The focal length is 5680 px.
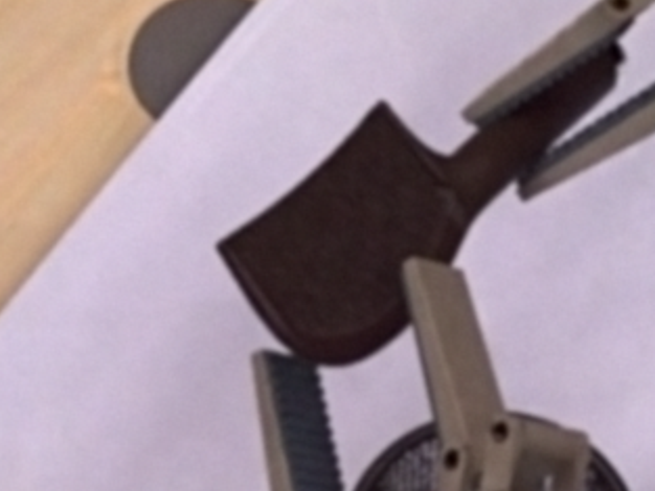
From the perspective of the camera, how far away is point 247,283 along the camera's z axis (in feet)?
5.07

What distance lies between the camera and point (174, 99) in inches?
75.41

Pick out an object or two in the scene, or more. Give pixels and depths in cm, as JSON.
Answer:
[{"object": "dark brown comb", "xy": [331, 220], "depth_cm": 158.4}]

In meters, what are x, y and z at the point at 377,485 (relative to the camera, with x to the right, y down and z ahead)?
(0.015, 0.073, 1.717)

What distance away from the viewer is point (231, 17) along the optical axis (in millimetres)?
1930

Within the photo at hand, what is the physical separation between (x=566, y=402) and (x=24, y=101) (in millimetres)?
222

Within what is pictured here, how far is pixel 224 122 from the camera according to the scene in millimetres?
1886

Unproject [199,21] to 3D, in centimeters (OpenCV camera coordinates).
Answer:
(-4.3, -7.6, 192.9)

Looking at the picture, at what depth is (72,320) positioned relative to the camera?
185.3cm

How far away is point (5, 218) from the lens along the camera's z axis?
1898 mm

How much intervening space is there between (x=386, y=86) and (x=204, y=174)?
0.07 metres

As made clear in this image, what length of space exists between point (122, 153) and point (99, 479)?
0.444ft

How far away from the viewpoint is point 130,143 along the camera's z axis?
1.91 metres

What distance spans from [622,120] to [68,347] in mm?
272

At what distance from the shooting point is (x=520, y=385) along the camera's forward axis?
1.84 meters
